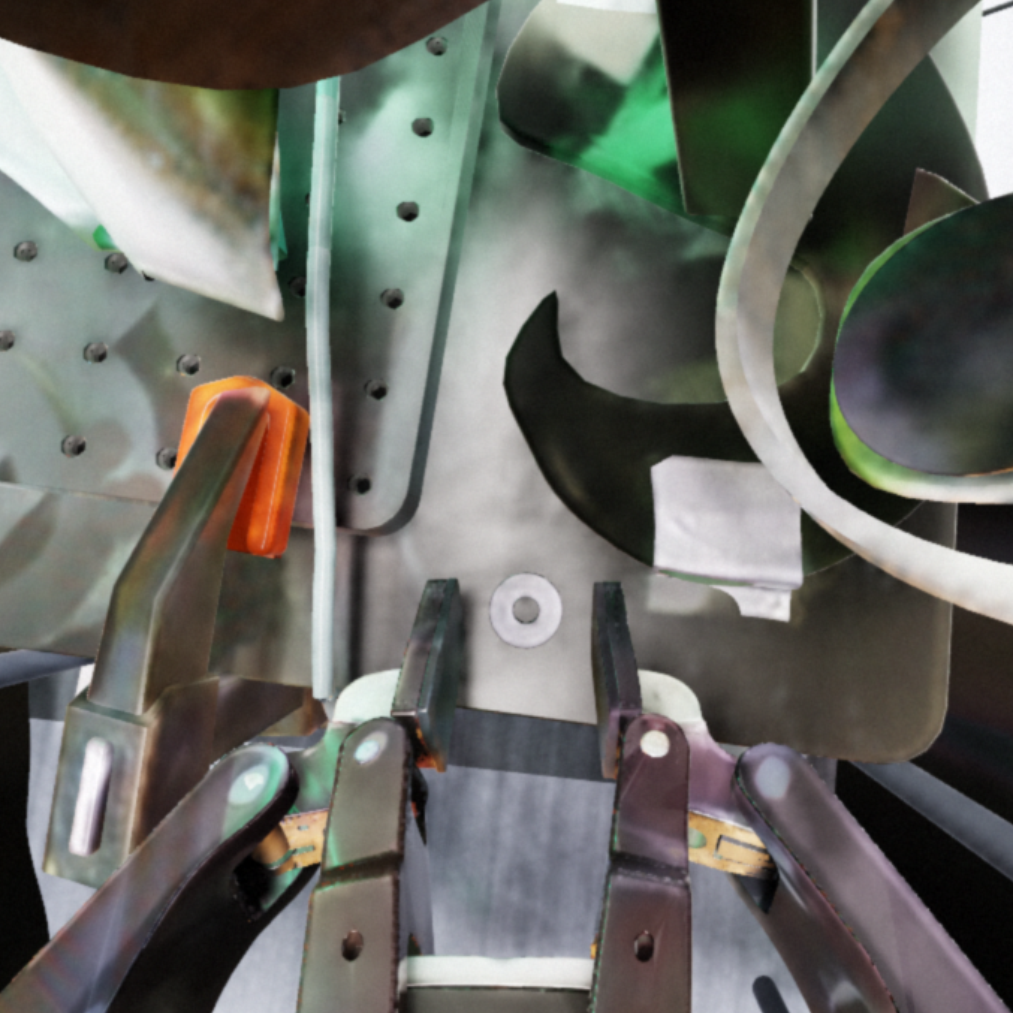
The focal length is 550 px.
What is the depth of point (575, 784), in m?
0.95
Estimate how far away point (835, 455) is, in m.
0.15
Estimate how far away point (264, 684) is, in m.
0.16
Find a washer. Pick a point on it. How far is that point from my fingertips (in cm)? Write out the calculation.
Where the fingertips would meet: pixel (525, 609), depth ≈ 13.9 cm
Washer: pixel (549, 612), depth ≈ 14.6 cm
Forward = object depth − fingertip depth = 14.6 − 13.9 = 0.7 cm
Right of the fingertips ≈ 0.6 cm
Down from the fingertips ≈ 0.4 cm
Total distance = √(forward² + right² + down²) = √(0.7² + 0.6² + 0.4²) = 1.0 cm
